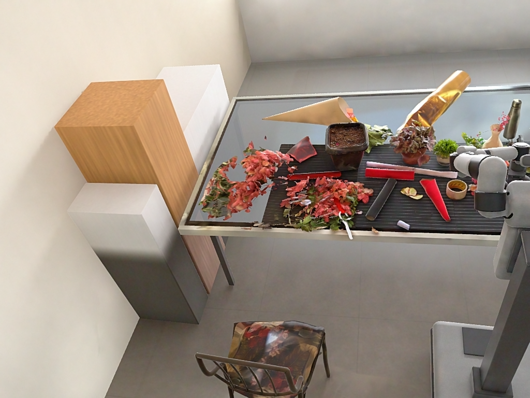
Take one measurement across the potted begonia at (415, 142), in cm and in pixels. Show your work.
True size ≈ 20.4 cm
Opposite edges: (403, 127), (430, 159)
Size in pixels = √((430 − 403)² + (159 − 127)²) = 42 px
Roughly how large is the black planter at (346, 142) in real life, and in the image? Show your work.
True size ≈ 24.4 cm
Opposite edges: (345, 122), (348, 169)
Size in pixels = √((348 − 345)² + (169 − 122)²) = 47 px
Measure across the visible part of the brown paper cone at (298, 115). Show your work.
True size ≈ 52.9 cm
Opposite edges: (266, 120), (352, 108)
Size in pixels = √((352 − 266)² + (120 − 108)²) = 87 px
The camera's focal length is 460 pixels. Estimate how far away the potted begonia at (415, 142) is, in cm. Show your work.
Distance = focal length × true size ÷ size in pixels = 460 × 20.4 ÷ 42 = 223.4 cm
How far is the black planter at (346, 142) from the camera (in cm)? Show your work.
Distance = focal length × true size ÷ size in pixels = 460 × 24.4 ÷ 47 = 238.8 cm
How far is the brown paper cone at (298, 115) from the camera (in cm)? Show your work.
Distance = focal length × true size ÷ size in pixels = 460 × 52.9 ÷ 87 = 279.7 cm
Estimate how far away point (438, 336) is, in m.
2.36
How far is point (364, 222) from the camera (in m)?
2.14
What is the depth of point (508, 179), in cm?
195.2
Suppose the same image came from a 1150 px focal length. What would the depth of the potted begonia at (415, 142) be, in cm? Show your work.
Distance = focal length × true size ÷ size in pixels = 1150 × 20.4 ÷ 42 = 558.6 cm
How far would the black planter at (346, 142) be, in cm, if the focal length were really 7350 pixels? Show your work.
Distance = focal length × true size ÷ size in pixels = 7350 × 24.4 ÷ 47 = 3815.7 cm
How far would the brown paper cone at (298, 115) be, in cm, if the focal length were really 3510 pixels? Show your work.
Distance = focal length × true size ÷ size in pixels = 3510 × 52.9 ÷ 87 = 2134.2 cm
